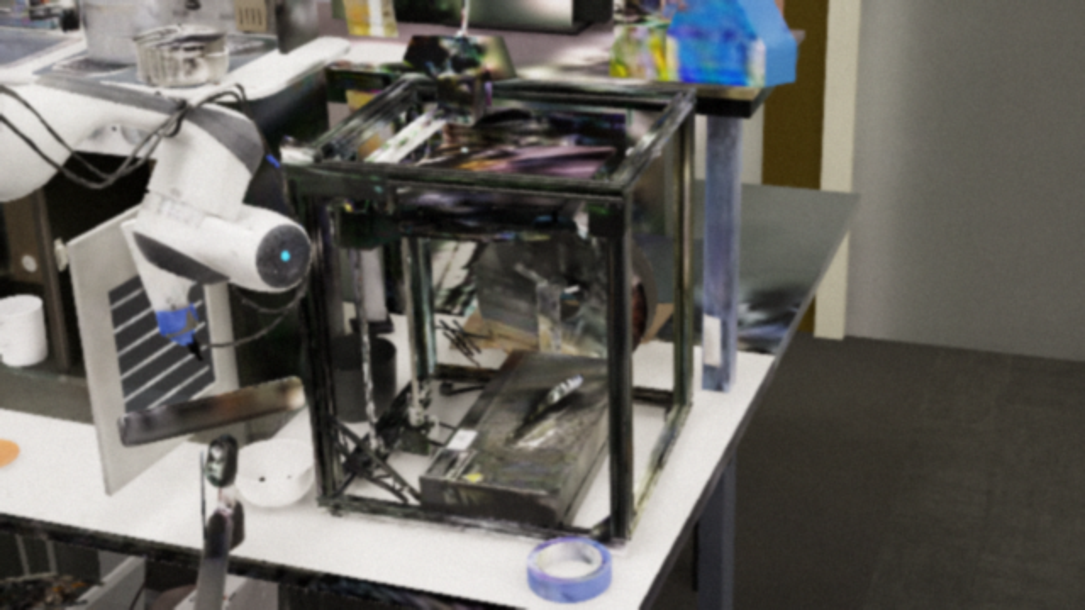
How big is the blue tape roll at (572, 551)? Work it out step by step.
True size ≈ 9.9 cm
Edge pixels: (527, 570), (612, 570)
Apparent size = 612 - 527 = 85 px
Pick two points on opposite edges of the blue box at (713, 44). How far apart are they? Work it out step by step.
True size ≈ 17.1 cm
Edge pixels: (666, 44), (796, 44)
Apparent size = 796 - 666 = 130 px
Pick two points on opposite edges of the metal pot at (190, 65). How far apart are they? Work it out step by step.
True size ≈ 11.5 cm
Edge pixels: (137, 66), (228, 59)
Apparent size = √((228 - 137)² + (66 - 59)²) = 91 px
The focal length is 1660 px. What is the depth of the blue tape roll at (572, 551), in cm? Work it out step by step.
Depth = focal length · true size / apparent size = 1660 · 9.9 / 85 = 193.3 cm
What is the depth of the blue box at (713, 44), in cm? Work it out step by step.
Depth = focal length · true size / apparent size = 1660 · 17.1 / 130 = 218.4 cm
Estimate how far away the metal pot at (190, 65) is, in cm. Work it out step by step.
Depth = focal length · true size / apparent size = 1660 · 11.5 / 91 = 209.8 cm
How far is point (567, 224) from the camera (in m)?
1.981
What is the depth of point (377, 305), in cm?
264.9
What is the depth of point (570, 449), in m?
2.122
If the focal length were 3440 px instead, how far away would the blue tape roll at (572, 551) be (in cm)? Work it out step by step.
Depth = focal length · true size / apparent size = 3440 · 9.9 / 85 = 400.7 cm
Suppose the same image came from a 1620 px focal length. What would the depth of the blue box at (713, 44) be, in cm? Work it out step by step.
Depth = focal length · true size / apparent size = 1620 · 17.1 / 130 = 213.1 cm
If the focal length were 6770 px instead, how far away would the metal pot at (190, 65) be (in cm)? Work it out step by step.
Depth = focal length · true size / apparent size = 6770 · 11.5 / 91 = 855.5 cm
